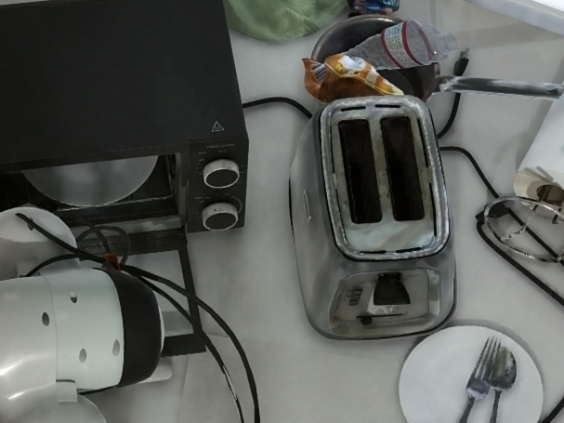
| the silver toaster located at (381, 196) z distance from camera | 3.16 metres |
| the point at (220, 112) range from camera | 3.17 metres |
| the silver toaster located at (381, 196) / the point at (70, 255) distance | 0.66 metres |
